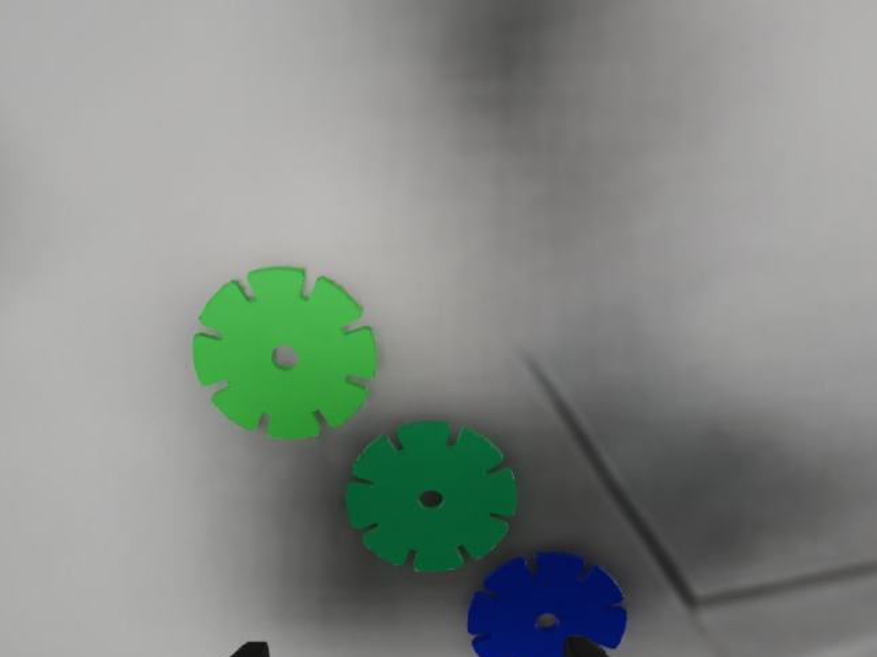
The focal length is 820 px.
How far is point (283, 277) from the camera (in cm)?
14.1
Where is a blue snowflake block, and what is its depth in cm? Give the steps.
Location: (503, 627)
Edges: (476, 654), (610, 576)
Apparent size = √((610 − 476)² + (654 − 576)²) = 155 px
Real size ≈ 3.3 cm
Distance = focal length × real size / apparent size = 820 × 3.3 / 155 = 17.5 cm
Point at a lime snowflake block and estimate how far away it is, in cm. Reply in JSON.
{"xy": [246, 326], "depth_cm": 14.4}
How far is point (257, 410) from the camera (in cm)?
15.0
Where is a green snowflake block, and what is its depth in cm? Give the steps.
Location: (428, 472)
Edges: (345, 496), (516, 496)
Apparent size = 516 − 345 = 171 px
Real size ≈ 3.3 cm
Distance = focal length × real size / apparent size = 820 × 3.3 / 171 = 15.8 cm
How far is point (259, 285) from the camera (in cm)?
14.1
